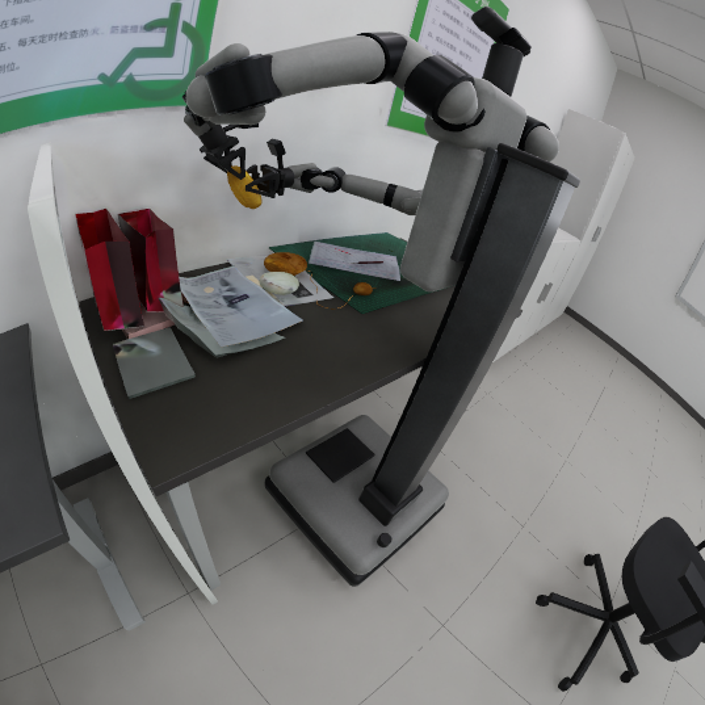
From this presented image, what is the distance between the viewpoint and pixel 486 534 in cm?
127.7

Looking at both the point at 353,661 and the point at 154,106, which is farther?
the point at 353,661

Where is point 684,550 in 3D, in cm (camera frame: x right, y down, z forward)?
(120.4, 66.2, 77.6)

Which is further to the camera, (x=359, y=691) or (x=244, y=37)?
(x=359, y=691)

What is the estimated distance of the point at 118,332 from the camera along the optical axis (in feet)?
2.26

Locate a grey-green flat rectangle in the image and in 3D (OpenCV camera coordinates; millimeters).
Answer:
[143,366], at (-396, 20, 616)

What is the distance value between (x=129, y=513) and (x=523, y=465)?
5.748 ft

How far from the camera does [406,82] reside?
16.88 inches

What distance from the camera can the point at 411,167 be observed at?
1.39 meters

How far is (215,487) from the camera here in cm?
121.6

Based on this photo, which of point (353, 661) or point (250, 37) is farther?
point (353, 661)

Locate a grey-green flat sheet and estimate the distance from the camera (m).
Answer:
(185, 319), 0.706 m

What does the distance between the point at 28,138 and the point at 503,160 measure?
962 millimetres

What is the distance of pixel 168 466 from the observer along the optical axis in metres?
0.48

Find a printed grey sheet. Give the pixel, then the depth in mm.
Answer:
[244,317], 804 mm

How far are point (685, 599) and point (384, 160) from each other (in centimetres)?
189.3

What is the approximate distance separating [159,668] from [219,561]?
1.398 ft

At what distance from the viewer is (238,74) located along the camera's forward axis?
12.81 inches

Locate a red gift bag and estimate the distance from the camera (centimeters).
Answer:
[101, 248], 54.8 centimeters

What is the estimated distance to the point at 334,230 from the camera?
1328mm

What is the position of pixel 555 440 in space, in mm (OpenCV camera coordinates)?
(1168, 478, 1822)

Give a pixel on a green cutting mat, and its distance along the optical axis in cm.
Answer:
(380, 299), 101.0 cm
